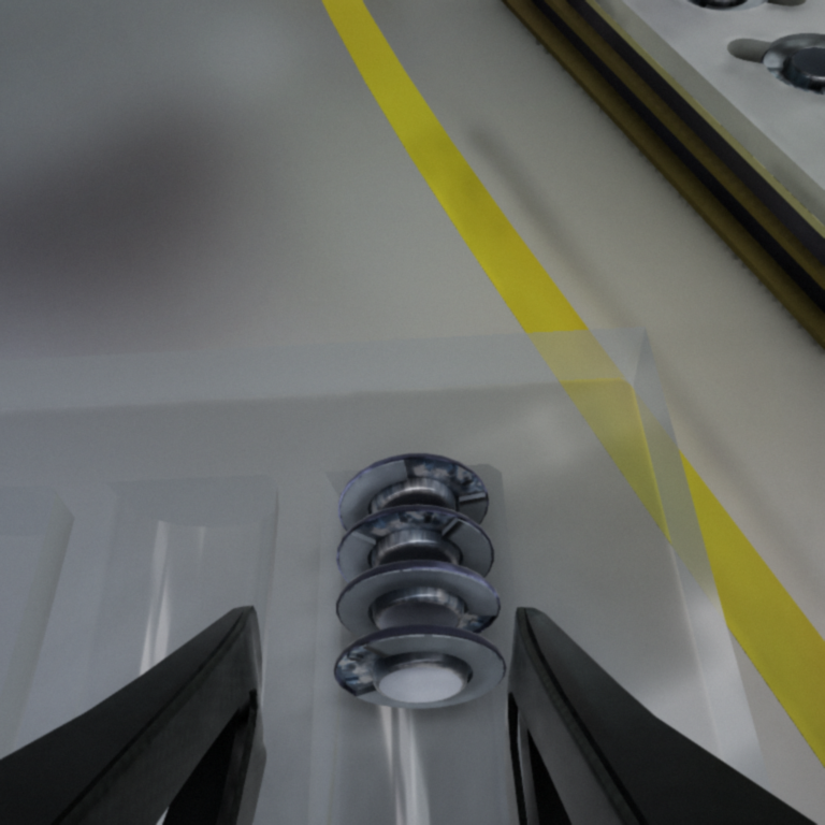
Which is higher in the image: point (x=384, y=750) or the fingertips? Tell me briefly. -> The fingertips are higher in the image.
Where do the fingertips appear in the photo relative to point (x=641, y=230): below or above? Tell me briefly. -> The fingertips appear below point (x=641, y=230) in the photo.
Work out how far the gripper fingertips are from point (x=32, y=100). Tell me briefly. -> About 10.5 in.
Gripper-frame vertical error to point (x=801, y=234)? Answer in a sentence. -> Moving 1.8 in up aligns it.
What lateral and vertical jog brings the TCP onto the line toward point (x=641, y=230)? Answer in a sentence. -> It needs 3.0 in to the right and 1.8 in up.
